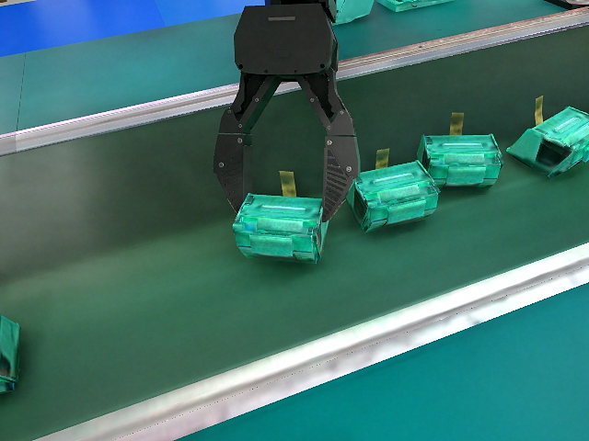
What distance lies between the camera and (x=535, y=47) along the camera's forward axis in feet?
2.551

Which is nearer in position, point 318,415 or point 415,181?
point 318,415

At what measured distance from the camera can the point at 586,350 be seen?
0.369m

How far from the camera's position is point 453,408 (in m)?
0.341

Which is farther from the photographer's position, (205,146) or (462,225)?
(205,146)

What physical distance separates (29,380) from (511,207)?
462 millimetres

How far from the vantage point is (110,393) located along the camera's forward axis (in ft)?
1.213

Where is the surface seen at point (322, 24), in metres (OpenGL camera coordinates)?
(0.022, 0.155, -0.390)

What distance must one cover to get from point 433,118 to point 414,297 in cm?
29.9

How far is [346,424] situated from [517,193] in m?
0.315

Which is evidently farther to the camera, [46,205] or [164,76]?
[164,76]

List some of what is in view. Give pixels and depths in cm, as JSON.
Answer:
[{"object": "green module", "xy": [544, 146], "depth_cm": 51.7}]

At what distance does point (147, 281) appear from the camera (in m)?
0.451

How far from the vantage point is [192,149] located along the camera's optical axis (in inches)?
24.06

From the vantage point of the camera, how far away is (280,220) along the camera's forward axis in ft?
1.388

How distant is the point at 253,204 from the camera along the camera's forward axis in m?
0.440

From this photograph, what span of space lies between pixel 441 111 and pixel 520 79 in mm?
151

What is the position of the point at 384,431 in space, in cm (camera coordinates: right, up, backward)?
(6.0, -14.2, -33.2)
